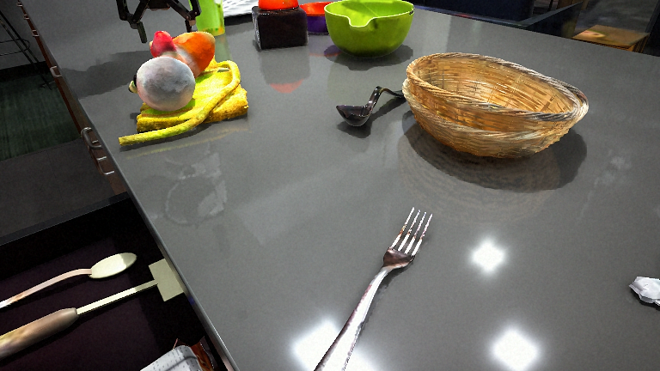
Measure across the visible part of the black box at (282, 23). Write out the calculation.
Real span ≈ 12.1 cm
Opposite edges: (253, 26), (306, 21)
Span in pixels = √((306 - 253)² + (26 - 21)²) = 53 px
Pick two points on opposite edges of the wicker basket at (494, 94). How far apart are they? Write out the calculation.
Real span ≈ 19.5 cm
Opposite edges: (407, 77), (579, 112)
Span in pixels = √((579 - 407)² + (112 - 77)²) = 176 px
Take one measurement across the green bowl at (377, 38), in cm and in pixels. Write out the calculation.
Real span ≈ 16.7 cm
Opposite edges: (327, 29), (409, 29)
Span in pixels = 409 - 327 = 82 px
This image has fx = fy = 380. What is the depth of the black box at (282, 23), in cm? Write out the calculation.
Depth = focal length · real span / span in pixels = 380 · 12.1 / 53 = 86.8 cm
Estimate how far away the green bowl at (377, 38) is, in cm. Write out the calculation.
Depth = focal length · real span / span in pixels = 380 · 16.7 / 82 = 77.4 cm
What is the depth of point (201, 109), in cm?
58.4
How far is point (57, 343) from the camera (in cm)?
42.2
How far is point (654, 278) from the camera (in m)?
0.31
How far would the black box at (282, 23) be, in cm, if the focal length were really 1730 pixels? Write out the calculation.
Depth = focal length · real span / span in pixels = 1730 · 12.1 / 53 = 395.0 cm
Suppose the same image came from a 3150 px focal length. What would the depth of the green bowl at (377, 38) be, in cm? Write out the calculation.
Depth = focal length · real span / span in pixels = 3150 · 16.7 / 82 = 641.5 cm
